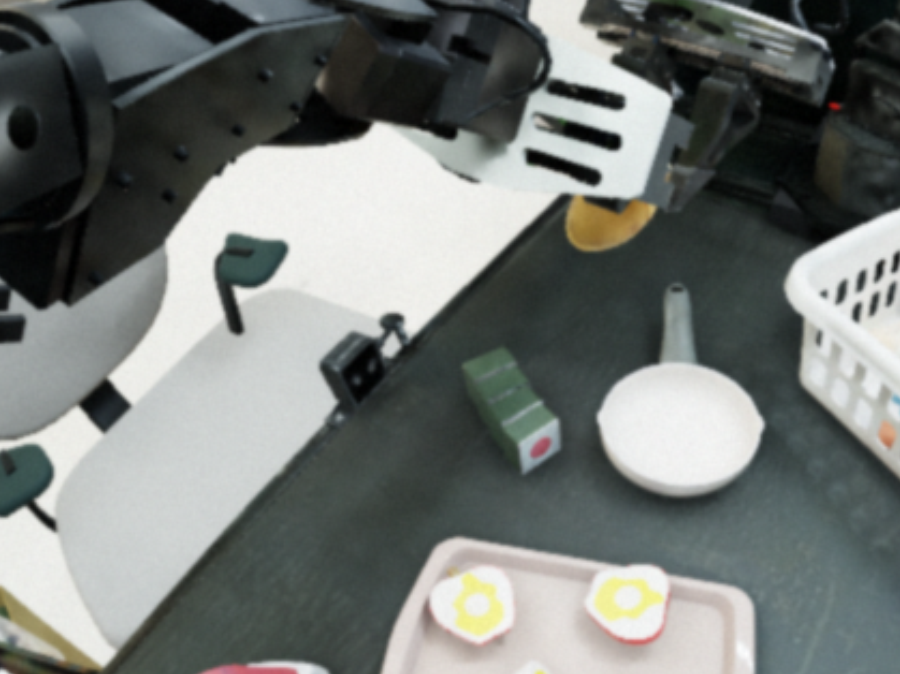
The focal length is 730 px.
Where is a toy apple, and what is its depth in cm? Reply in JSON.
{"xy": [477, 593], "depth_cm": 44.7}
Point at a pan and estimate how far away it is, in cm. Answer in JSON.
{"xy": [684, 413], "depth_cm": 55.4}
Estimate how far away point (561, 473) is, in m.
0.532
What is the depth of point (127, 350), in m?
1.021
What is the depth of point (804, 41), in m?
0.330
